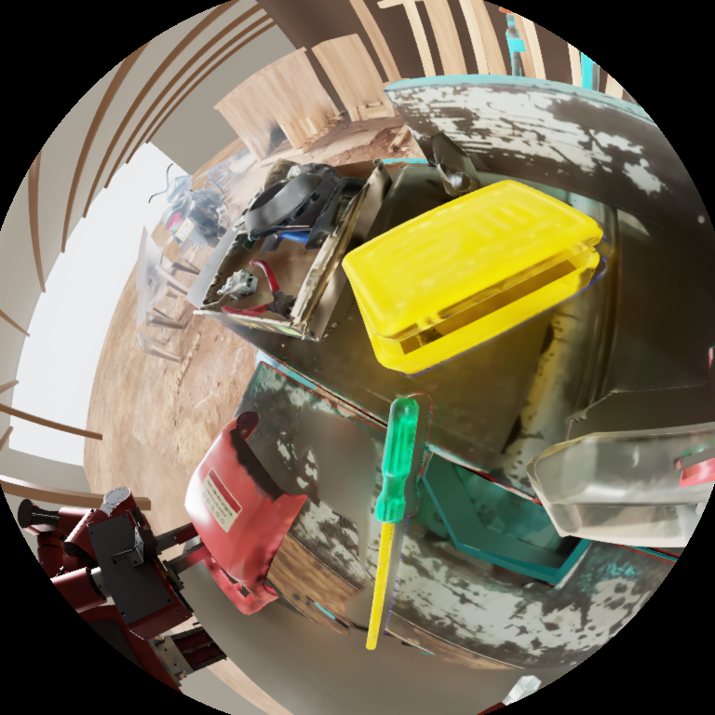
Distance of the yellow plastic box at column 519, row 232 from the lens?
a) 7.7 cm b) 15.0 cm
b)
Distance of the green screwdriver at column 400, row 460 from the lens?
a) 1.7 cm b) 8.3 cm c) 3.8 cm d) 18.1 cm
d)
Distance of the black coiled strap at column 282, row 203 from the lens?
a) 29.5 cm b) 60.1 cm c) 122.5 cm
a)
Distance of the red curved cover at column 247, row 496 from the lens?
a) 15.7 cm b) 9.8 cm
a)
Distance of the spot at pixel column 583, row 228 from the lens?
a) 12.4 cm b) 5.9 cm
a)
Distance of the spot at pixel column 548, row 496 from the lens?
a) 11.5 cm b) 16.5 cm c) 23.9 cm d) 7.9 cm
d)
